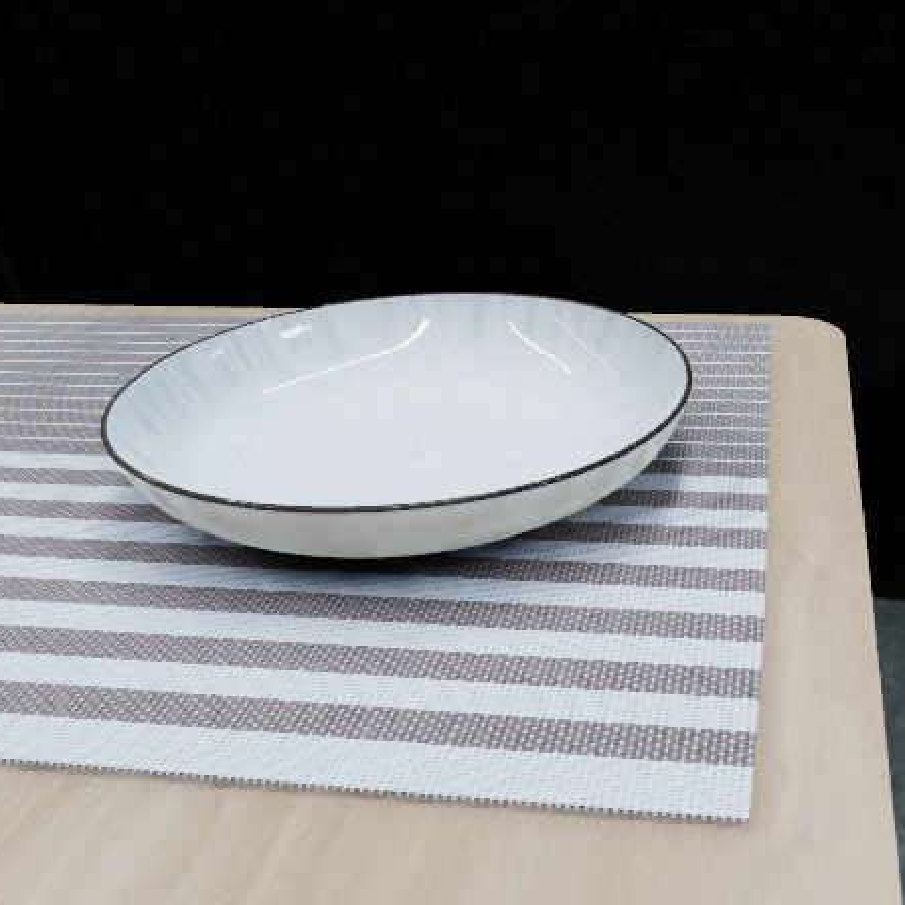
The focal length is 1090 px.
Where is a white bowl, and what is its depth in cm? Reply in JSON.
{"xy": [266, 436], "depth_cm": 36.8}
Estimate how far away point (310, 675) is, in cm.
25.9
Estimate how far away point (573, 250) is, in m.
1.476
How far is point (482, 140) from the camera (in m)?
1.429
